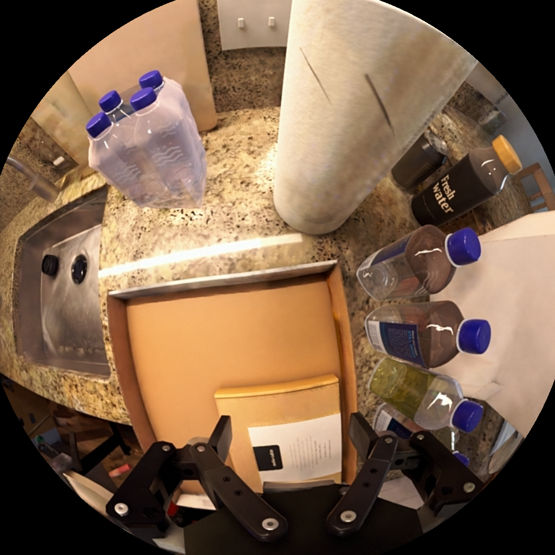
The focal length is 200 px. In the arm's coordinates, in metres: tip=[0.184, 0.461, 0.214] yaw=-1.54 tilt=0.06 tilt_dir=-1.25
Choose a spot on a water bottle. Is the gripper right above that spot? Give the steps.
Water bottle: at (427, 327)
Going straight down, the gripper lands at: (279, 371)
Offset right in the picture: about 0.126 m
Offset up in the picture: about 0.064 m
Picture right, in the arm's axes = (cos(yaw), sin(yaw)) = (cos(-1.54), sin(-1.54)) = (0.031, -1.000)
Picture up, in the arm's axes = (-sin(yaw), cos(yaw)) = (1.000, 0.031)
Move = offset right * picture right + offset up * picture up = 0.126 * (0.031, -1.000) + 0.064 * (1.000, 0.031) = (0.068, -0.124) m
Target = tip + move = (0.184, 0.461) + (0.068, -0.124) = (0.252, 0.337) m
Distance to move = sqrt(0.068^2 + (-0.124)^2) = 0.141 m
Lined up (within 0.02 m)? 0.141 >= 0.02, so no
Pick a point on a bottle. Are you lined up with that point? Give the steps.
Bottle: at (444, 194)
Going straight down, the gripper lands at: (279, 371)
Offset right in the picture: about 0.251 m
Offset up in the picture: about 0.247 m
Picture right, in the arm's axes = (cos(yaw), sin(yaw)) = (cos(-1.54), sin(-1.54)) = (0.031, -1.000)
Picture up, in the arm's axes = (-sin(yaw), cos(yaw)) = (1.000, 0.031)
Move = offset right * picture right + offset up * picture up = 0.251 * (0.031, -1.000) + 0.247 * (1.000, 0.031) = (0.255, -0.243) m
Target = tip + move = (0.184, 0.461) + (0.255, -0.243) = (0.439, 0.218) m
Distance to move = sqrt(0.255^2 + (-0.243)^2) = 0.352 m
Lined up (within 0.02 m)? 0.352 >= 0.02, so no
